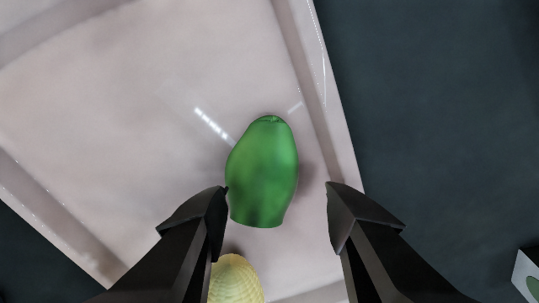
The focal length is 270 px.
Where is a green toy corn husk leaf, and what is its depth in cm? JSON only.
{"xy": [256, 198], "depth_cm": 12.1}
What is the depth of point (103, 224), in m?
0.142
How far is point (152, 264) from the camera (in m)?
0.072
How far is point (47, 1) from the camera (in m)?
0.081
